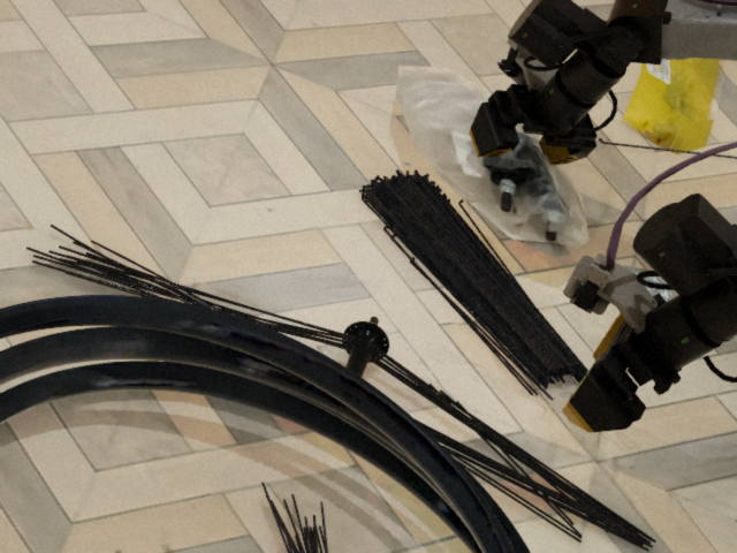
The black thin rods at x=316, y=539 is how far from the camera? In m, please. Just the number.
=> 2.69
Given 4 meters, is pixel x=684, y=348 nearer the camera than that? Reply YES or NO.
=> YES
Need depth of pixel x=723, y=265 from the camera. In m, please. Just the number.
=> 2.44
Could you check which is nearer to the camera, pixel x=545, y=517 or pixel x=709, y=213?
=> pixel x=709, y=213
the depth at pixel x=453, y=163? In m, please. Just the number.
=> 3.22
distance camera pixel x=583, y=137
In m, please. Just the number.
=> 3.21
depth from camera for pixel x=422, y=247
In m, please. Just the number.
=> 3.16
